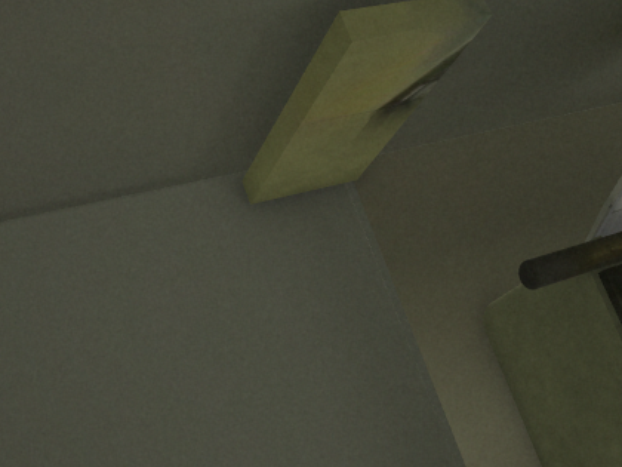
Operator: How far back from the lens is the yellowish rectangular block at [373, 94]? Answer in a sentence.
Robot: The camera is separated from the yellowish rectangular block at [373, 94] by 57.4 centimetres.
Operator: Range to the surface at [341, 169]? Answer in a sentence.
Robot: In camera coordinates, the surface at [341, 169] has a depth of 69.0 centimetres.
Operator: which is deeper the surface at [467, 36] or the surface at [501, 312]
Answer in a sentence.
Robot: Of the surface at [467, 36] and the surface at [501, 312], the more remote from the camera is the surface at [501, 312].
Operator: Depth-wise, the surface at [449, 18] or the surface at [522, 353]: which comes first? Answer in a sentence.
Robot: In the depth comparison of the surface at [449, 18] and the surface at [522, 353], the closer one is the surface at [449, 18].
